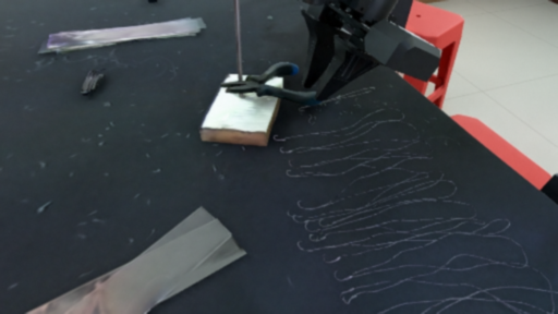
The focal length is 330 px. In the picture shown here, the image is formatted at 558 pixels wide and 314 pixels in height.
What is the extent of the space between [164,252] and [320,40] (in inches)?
9.96

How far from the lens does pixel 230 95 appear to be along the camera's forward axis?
36.2cm

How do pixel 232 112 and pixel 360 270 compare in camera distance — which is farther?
pixel 232 112

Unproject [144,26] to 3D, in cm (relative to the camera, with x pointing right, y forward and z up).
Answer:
(-21.3, 51.6, 20.6)

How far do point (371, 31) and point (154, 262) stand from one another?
0.248 meters

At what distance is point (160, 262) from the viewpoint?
24.4 cm

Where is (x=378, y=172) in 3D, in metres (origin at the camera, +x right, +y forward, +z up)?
(0.094, 0.306, -0.015)

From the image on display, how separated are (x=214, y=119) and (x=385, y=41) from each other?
6.96 inches

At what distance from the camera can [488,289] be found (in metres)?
0.229

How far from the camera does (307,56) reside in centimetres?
35.3

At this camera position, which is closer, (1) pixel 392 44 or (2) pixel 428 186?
(1) pixel 392 44

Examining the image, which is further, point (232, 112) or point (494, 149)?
point (494, 149)

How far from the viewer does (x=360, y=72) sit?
33.2cm

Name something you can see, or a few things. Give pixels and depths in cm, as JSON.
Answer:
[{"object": "grey plastic sleeve", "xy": [183, 226], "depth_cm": 26.6}, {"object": "pliers", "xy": [284, 94], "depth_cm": 35.4}, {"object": "flat pinched strip", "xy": [161, 270], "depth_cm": 23.9}, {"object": "white faced block", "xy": [252, 119], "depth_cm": 33.3}]

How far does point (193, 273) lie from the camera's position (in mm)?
238

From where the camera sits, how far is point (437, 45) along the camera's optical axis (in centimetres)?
119.4

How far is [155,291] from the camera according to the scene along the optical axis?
22.9cm

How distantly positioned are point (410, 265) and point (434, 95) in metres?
1.352
